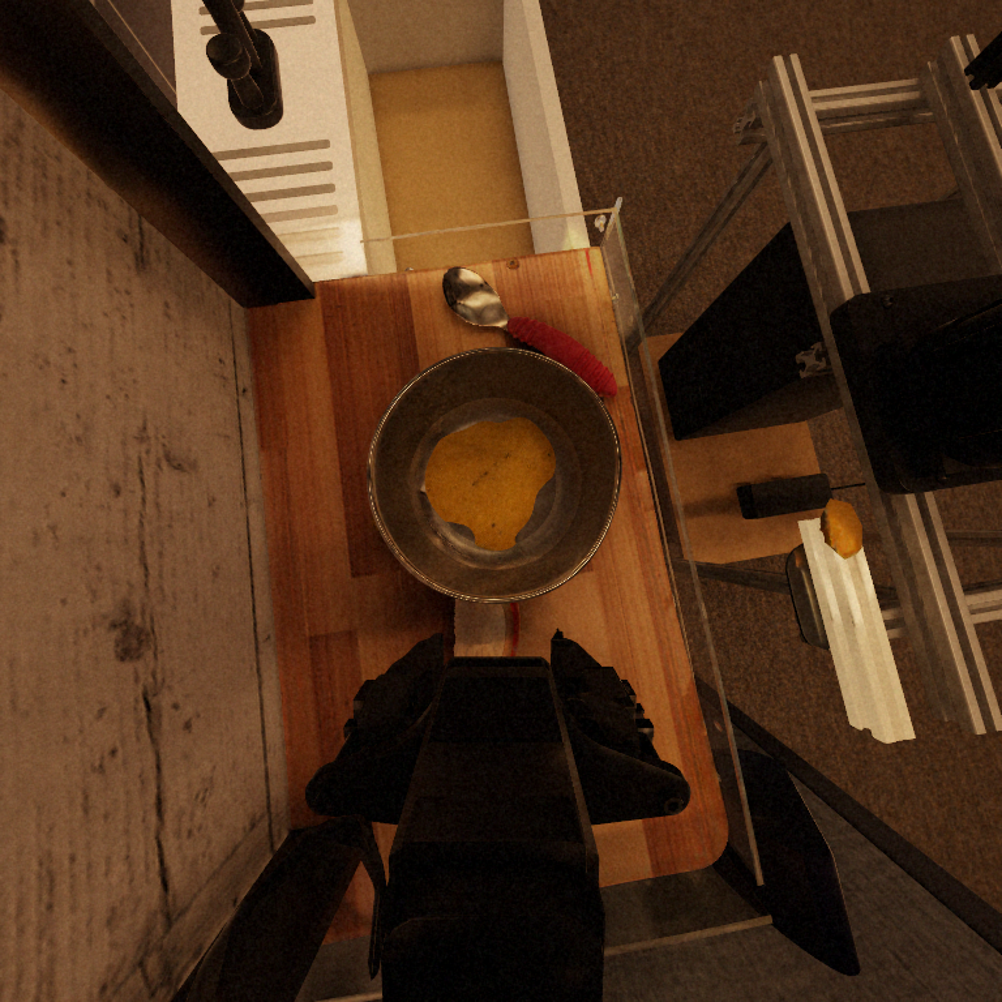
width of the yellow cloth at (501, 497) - 0.068 m.
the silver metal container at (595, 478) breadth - 0.118 m.
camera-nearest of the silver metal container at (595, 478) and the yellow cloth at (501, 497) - The silver metal container.
